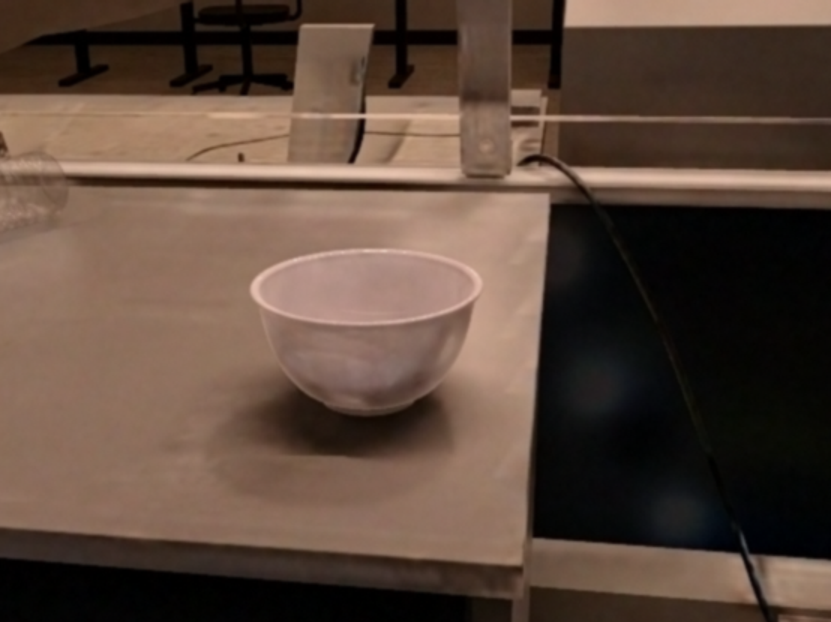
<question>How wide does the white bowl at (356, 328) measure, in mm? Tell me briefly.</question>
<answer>Somewhere near 107 mm.</answer>
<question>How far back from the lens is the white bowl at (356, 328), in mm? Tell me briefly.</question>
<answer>Looks like 584 mm.</answer>
